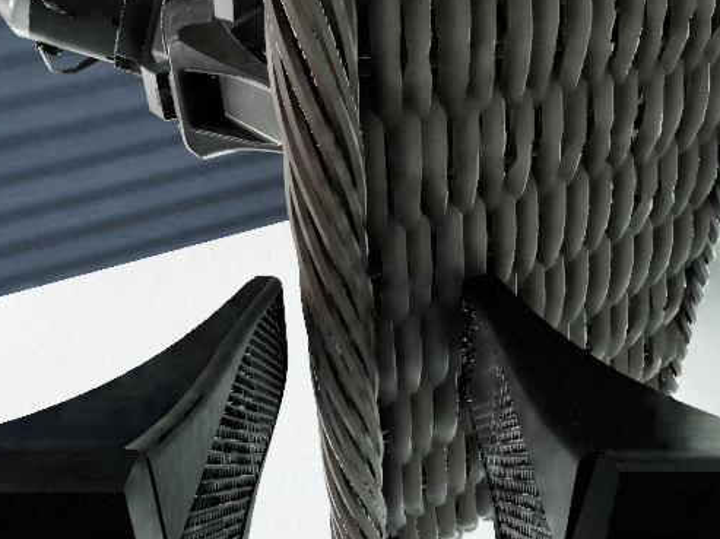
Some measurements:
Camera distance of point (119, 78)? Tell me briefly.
Maybe 53.1 inches.
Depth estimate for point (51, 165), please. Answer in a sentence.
Its depth is about 55.4 inches.
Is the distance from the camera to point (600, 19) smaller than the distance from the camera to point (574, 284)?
yes
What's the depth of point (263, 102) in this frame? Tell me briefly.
About 9.0 inches from the camera.
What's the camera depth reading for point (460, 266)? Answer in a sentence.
Its depth is about 4.6 inches.
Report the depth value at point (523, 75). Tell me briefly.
Somewhere near 4.0 inches.
